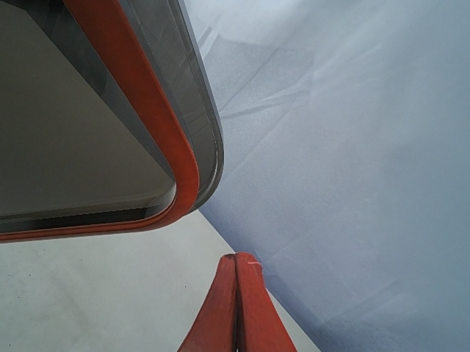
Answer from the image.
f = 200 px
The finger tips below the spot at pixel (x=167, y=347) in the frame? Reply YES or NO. NO
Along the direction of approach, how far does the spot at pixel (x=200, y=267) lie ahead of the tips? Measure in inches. 10.7
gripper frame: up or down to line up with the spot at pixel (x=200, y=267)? down
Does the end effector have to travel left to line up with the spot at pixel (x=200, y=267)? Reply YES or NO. YES
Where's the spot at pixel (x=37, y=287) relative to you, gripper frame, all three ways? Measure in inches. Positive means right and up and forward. -10.1, -6.6, 4.9
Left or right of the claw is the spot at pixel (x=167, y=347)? left
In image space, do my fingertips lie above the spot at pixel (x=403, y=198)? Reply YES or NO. NO
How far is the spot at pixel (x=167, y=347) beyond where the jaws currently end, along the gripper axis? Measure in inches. 4.8
